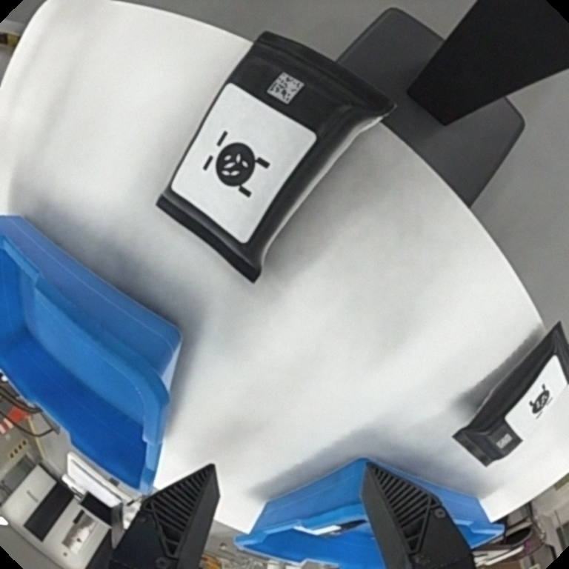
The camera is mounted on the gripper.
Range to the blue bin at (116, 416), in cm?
26.3

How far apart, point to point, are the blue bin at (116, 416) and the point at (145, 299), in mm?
196

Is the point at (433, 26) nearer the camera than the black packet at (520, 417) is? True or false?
False.

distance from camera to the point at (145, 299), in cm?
19.8

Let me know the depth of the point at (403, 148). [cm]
13.1

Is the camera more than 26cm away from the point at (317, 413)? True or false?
False.

